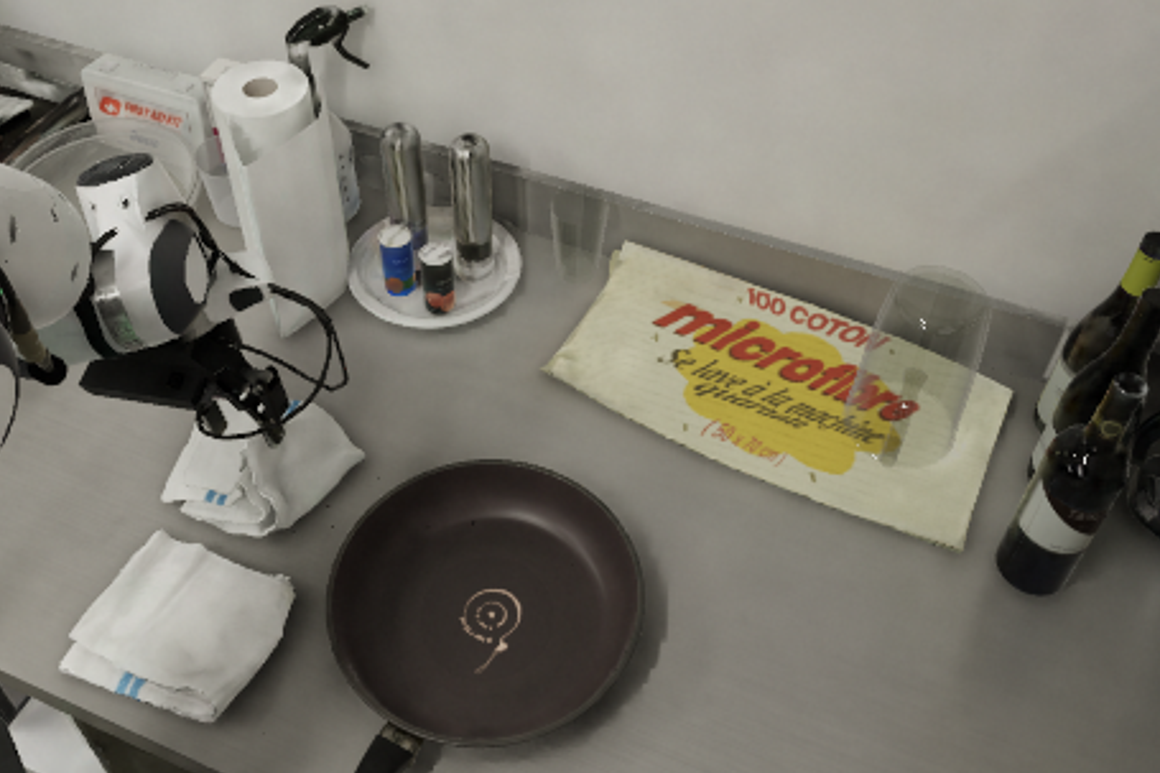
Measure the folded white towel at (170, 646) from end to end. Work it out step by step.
True size: about 15.9 cm
Endpoints: (149, 704), (208, 548)
Size in the image = sqrt((208 - 149)^2 + (704 - 548)^2) = 167 px
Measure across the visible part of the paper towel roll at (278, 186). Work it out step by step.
True size: about 13.3 cm
Endpoints: (235, 197), (336, 173)
Size in the image = sqrt((336 - 235)^2 + (197 - 173)^2) = 104 px
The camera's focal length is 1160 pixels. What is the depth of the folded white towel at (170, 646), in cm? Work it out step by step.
Depth = focal length * true size / size in the image = 1160 * 15.9 / 167 = 110.4 cm
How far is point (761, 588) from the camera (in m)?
1.210
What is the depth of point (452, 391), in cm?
139.7
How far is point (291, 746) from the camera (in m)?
1.086
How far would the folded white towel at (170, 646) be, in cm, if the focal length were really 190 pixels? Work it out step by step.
Depth = focal length * true size / size in the image = 190 * 15.9 / 167 = 18.1 cm
